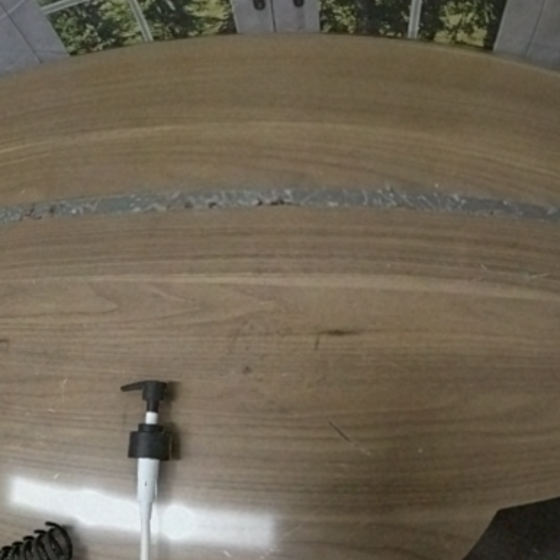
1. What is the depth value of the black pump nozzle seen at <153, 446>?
25.3cm
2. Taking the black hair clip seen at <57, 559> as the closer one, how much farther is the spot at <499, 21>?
20.8cm
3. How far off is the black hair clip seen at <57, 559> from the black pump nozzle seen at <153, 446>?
11.4cm
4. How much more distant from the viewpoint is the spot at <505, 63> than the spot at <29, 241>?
10.0cm
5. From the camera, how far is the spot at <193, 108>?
41.8cm
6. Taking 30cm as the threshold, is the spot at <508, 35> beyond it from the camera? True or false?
True
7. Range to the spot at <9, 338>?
31.6cm
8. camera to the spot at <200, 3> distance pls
43.4cm
